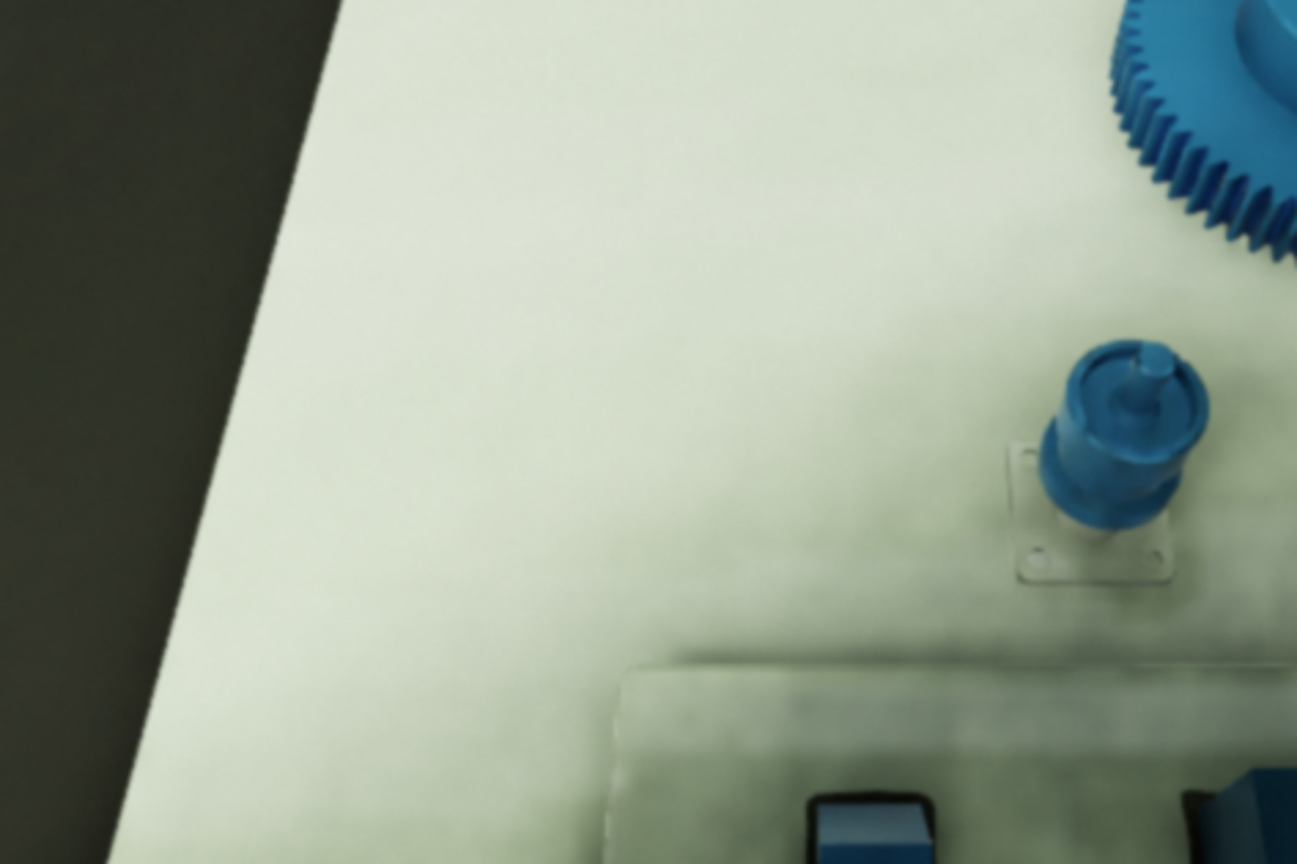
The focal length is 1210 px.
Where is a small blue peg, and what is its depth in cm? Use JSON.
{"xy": [1147, 440], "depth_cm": 11.4}
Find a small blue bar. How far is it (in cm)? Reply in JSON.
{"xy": [876, 843], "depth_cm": 9.7}
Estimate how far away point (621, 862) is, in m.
0.11
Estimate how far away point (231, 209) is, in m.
0.17
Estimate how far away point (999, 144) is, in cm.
16.4
